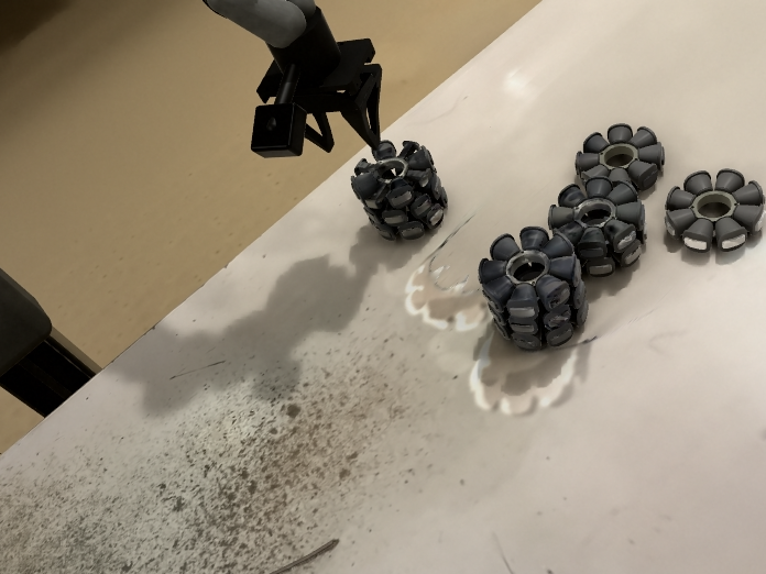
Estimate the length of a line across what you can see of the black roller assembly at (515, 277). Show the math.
True size ≈ 8.7 cm
Opposite edges: (482, 291), (574, 254)
Size in pixels = √((574 - 482)² + (291 - 254)²) = 99 px
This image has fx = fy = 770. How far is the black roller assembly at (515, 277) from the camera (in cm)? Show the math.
Distance = focal length · true size / size in pixels = 770 · 8.7 / 99 = 67.7 cm
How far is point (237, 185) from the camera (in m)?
2.45
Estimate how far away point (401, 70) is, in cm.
252.4
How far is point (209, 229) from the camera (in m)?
2.36
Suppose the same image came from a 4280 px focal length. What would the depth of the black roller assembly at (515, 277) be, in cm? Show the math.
Distance = focal length · true size / size in pixels = 4280 · 8.7 / 99 = 376.1 cm
